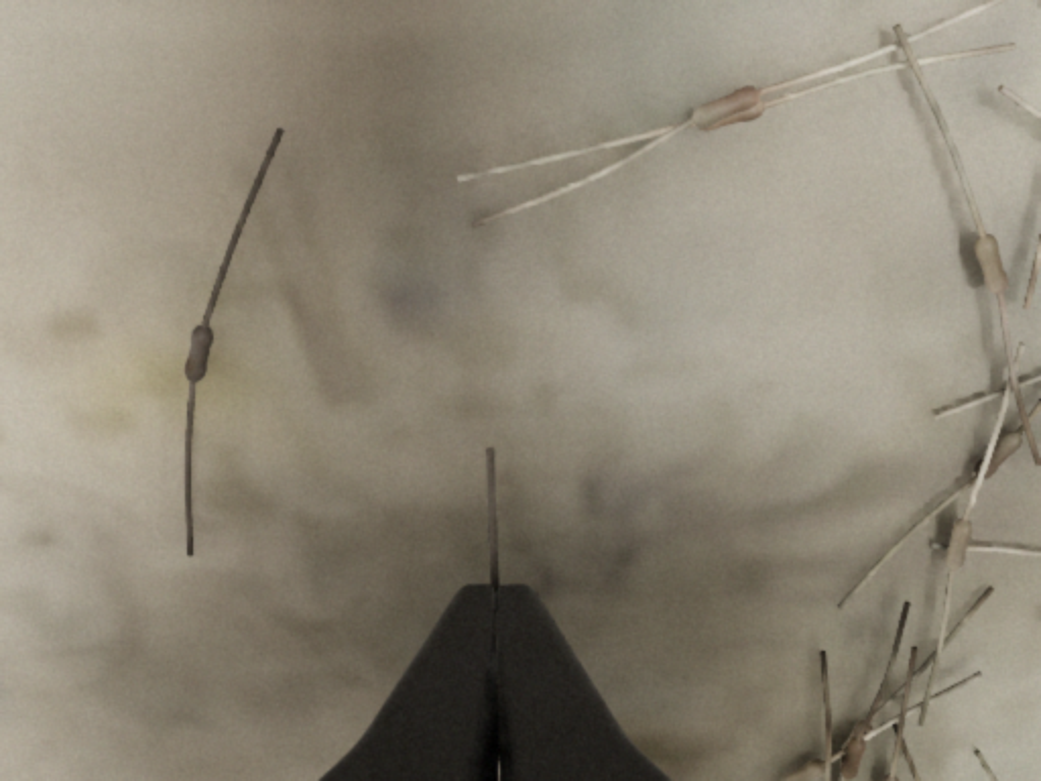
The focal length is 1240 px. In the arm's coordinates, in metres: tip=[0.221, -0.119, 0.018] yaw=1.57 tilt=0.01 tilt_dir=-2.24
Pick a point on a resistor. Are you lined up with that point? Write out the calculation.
Resistor: at (850, 761)
Going straight down, the gripper lands at: (499, 430)
Gap right in the image ≈ 0.046 m
Gap up in the image ≈ -0.050 m
Image right, in the arm's axes = (cos(yaw), sin(yaw)) = (cos(1.57), sin(1.57)) = (0.001, 1.000)
Image up, in the arm's axes = (-sin(yaw), cos(yaw)) = (-1.000, 0.001)
Move = gap right × image right + gap up × image up = 0.046 × (0.001, 1.000) + (-0.050) × (-1.000, 0.001) = (0.050, 0.046) m
Target = tip + move = (0.221, -0.119) + (0.050, 0.046) = (0.271, -0.073) m
Length of the move = √(0.050² + 0.046²) = 0.068 m
Lined up (within 0.02 m)? 0.068 ≥ 0.02, so no
